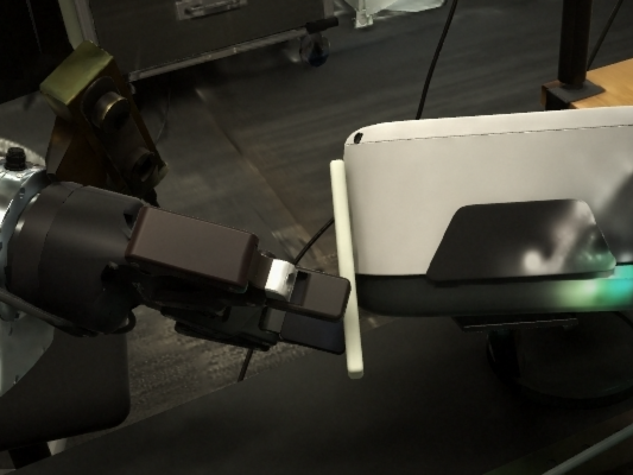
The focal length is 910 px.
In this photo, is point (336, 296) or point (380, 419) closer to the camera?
point (336, 296)

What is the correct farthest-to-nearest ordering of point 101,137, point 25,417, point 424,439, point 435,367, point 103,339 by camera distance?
point 103,339 → point 25,417 → point 435,367 → point 424,439 → point 101,137

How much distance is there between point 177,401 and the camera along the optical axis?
1.692 m

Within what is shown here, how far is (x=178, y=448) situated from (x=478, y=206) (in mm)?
276

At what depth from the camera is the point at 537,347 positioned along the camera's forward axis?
0.649m

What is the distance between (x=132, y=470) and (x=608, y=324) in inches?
13.78

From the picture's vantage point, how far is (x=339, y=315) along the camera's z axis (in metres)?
0.438

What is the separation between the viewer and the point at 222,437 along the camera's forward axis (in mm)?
613

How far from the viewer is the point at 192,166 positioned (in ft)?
7.877

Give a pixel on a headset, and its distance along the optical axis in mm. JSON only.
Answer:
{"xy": [409, 239], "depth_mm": 466}

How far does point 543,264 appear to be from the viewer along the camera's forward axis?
461mm

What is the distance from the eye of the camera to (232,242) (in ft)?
1.394

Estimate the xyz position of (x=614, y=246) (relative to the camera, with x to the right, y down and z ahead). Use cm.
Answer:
(15.1, 0.4, 46.0)

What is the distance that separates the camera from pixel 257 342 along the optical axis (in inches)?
20.72

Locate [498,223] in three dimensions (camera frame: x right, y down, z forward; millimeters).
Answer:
(92, -7, 461)

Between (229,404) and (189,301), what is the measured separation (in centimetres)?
20.2

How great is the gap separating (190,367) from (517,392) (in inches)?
47.84

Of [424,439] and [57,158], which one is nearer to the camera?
[57,158]
